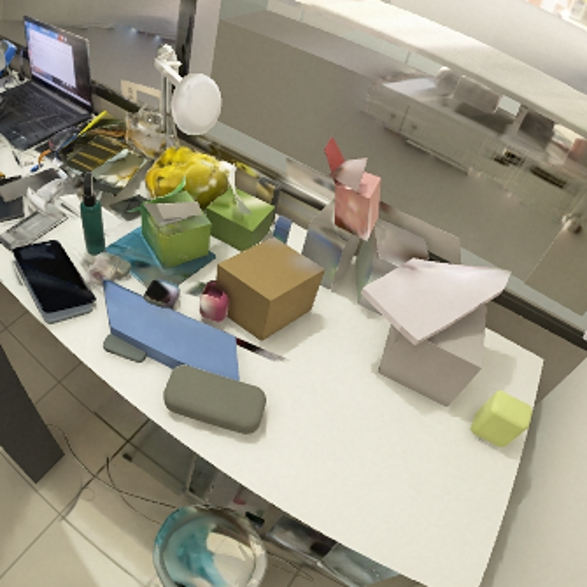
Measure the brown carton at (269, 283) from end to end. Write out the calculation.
True size ≈ 17.2 cm
Edges: (228, 309), (308, 259)
Apparent size = √((308 - 228)² + (309 - 259)²) = 94 px
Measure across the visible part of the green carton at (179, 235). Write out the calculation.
True size ≈ 14.2 cm
Edges: (159, 198), (193, 259)
Apparent size = √((193 - 159)² + (259 - 198)²) = 70 px
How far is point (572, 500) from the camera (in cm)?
61.1
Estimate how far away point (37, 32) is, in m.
1.127
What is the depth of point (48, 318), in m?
0.719
